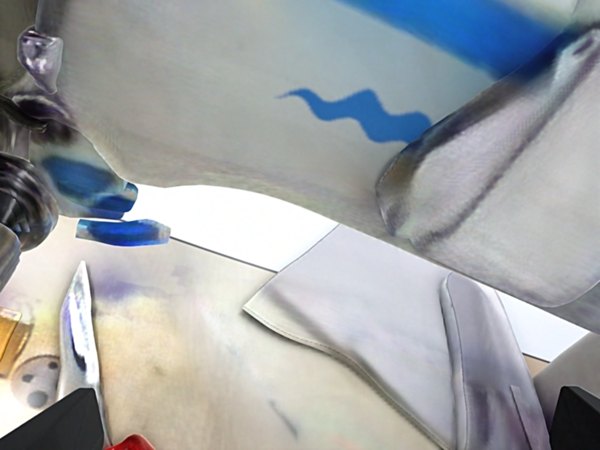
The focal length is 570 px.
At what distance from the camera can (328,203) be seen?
131 mm

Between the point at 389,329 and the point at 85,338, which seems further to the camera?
the point at 389,329

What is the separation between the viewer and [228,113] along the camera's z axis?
0.385 feet

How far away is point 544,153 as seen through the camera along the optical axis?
0.378 feet

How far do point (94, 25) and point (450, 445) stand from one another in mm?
261

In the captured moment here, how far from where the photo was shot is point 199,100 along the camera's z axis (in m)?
0.115

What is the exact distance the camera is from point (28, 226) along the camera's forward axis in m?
0.129

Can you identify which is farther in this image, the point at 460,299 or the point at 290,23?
the point at 460,299

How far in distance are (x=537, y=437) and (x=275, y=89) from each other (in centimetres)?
26.2

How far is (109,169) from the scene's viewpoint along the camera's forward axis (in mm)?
131

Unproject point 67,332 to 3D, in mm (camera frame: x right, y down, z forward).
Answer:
(-99, 46, 243)

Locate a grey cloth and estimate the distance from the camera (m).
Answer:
(341,287), 0.338 m

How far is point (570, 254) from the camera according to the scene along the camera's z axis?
0.128m

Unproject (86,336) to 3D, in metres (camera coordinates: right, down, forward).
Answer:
(-0.091, 0.048, 0.245)

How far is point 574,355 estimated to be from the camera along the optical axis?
0.311m

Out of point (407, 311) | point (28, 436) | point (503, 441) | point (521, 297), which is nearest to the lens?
point (28, 436)
